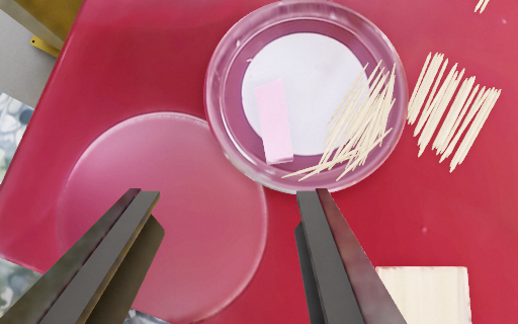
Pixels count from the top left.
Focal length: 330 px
[INFO] the pink eraser size along longest axis: 6 cm
[INFO] the pink eraser est. width: 2 cm
[INFO] viewer distance to the pink eraser: 23 cm
